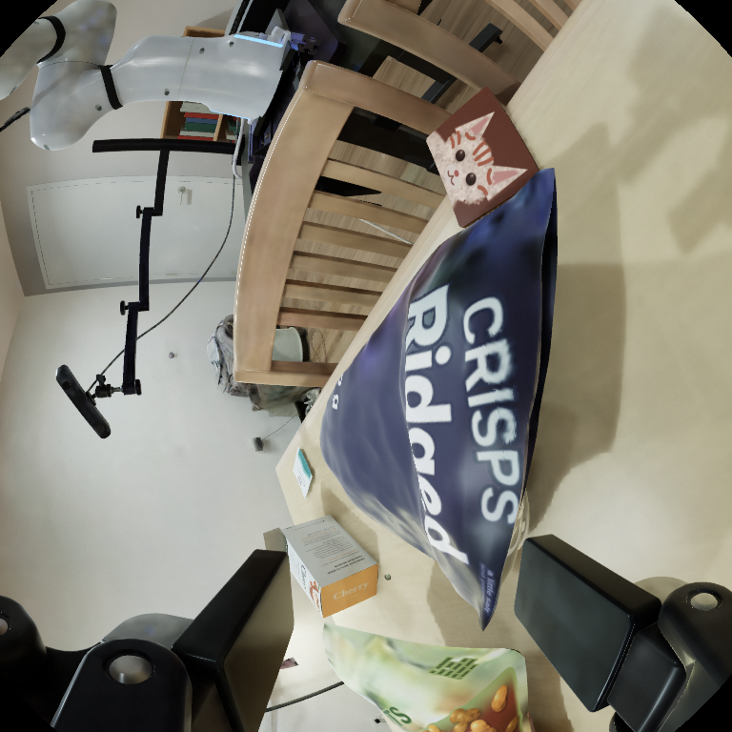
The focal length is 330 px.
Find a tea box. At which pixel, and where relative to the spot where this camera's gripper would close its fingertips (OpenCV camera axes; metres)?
(315, 550), offset (-0.079, 0.204, 0.338)

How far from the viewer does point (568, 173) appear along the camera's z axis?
15.4 cm

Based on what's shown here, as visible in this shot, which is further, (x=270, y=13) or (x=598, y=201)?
(x=270, y=13)

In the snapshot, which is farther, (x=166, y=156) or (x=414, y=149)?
(x=166, y=156)

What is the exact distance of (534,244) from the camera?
0.334 ft

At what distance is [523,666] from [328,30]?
69.1 centimetres

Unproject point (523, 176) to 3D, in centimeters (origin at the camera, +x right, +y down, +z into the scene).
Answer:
(10.5, -12.6, 17.8)

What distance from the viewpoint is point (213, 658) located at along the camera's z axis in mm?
24

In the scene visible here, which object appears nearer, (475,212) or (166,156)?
(475,212)

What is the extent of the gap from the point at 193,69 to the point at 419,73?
137.3cm

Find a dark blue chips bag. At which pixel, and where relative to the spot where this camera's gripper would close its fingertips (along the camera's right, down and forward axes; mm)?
[452, 380], offset (25, -42, 67)

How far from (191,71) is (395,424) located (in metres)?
0.517

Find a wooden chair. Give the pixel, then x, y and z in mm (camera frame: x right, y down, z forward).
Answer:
(273, 198), at (-106, -191, 334)

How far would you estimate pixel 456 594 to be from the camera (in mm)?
266

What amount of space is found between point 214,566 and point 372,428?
186.7 cm

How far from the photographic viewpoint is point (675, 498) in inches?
4.55

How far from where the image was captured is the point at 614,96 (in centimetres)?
11.0

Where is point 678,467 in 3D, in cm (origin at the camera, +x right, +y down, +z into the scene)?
(17.0, 5.5, 11.6)

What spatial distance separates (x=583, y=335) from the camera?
0.166 meters

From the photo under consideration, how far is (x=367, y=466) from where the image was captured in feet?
0.811
